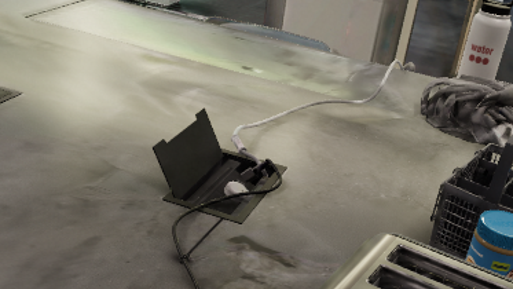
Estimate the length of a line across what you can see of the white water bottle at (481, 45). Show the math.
Physical size ≈ 9.0 cm
Edge pixels: (466, 41), (502, 52)
Apparent size = sqrt((502 - 466)^2 + (52 - 41)^2) = 38 px
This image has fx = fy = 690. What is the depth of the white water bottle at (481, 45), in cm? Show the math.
Distance from the camera = focal length * physical size / apparent size = 690 * 9.0 / 38 = 163.4 cm
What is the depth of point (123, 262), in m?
0.928
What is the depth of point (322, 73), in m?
1.774
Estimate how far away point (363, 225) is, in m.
1.108
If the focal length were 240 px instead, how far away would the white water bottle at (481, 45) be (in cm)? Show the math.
Distance from the camera = focal length * physical size / apparent size = 240 * 9.0 / 38 = 56.8 cm
